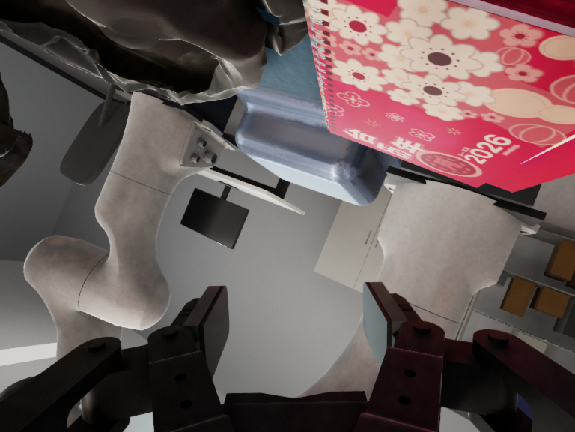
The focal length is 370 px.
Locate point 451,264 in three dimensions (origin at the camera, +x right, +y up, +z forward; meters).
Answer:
(0.184, -0.054, 0.409)

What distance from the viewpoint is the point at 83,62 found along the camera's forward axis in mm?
382

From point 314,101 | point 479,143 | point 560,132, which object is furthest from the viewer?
point 314,101

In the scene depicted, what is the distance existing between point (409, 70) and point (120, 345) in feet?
0.58

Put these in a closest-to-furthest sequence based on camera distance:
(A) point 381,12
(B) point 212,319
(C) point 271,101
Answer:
(B) point 212,319, (A) point 381,12, (C) point 271,101

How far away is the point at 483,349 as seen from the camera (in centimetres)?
9.4

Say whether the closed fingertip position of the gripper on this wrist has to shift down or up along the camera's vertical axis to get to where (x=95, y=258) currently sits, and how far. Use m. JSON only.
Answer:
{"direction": "down", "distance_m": 0.035}

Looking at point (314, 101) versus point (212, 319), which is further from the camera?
point (314, 101)

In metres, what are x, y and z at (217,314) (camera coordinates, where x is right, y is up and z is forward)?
(-0.025, -0.036, 0.132)

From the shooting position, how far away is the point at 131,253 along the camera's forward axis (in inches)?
24.16

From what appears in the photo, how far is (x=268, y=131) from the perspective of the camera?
55.8cm

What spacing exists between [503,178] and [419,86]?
0.491 feet

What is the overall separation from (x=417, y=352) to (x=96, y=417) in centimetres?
8.5

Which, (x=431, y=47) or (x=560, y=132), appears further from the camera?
(x=560, y=132)

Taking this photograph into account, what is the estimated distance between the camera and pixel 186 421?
6.5 centimetres

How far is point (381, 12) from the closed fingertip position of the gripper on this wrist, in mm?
128

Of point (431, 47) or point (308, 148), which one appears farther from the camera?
point (308, 148)

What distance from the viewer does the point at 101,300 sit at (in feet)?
1.98

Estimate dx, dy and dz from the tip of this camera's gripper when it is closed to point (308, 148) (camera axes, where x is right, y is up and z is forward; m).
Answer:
(0.026, 0.134, 0.378)

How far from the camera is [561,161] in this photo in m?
0.23

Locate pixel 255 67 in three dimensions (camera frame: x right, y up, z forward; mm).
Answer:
(-19, 90, 223)

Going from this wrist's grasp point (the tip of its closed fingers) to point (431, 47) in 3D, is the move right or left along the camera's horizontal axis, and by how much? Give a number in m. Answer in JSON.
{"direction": "right", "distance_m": 0.061}

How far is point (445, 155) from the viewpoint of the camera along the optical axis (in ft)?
0.92

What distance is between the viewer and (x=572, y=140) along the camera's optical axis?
20.0 cm

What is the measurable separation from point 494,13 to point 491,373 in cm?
11.9

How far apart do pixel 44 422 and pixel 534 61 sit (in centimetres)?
19.2

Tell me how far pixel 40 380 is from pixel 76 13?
1.191 ft
